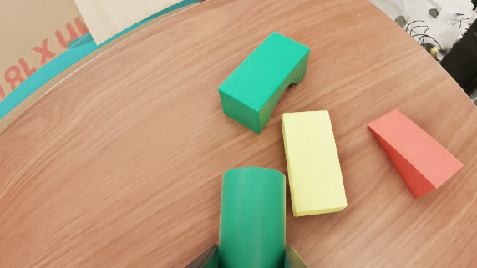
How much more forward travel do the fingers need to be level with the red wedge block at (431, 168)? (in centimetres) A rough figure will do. Around 4 cm
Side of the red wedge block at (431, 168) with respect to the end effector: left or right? Right
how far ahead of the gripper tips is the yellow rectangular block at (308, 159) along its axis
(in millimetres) Around 51 mm
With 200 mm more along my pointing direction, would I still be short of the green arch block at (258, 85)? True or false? False
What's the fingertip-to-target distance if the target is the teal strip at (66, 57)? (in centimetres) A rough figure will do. Around 28 cm
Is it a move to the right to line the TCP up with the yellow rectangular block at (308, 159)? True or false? True
